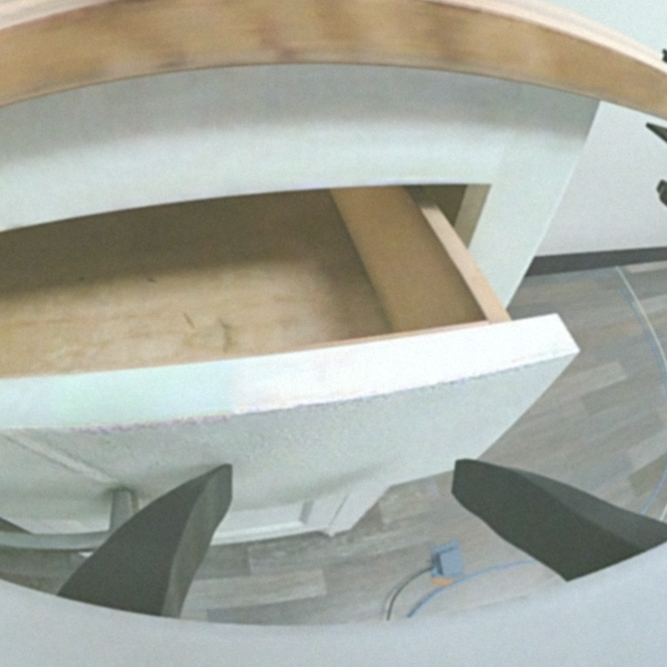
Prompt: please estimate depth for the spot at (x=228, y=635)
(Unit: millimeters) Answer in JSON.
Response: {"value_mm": 44}

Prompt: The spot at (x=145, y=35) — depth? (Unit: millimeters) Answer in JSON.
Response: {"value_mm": 85}

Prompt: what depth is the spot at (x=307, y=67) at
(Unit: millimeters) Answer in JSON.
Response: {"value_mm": 127}

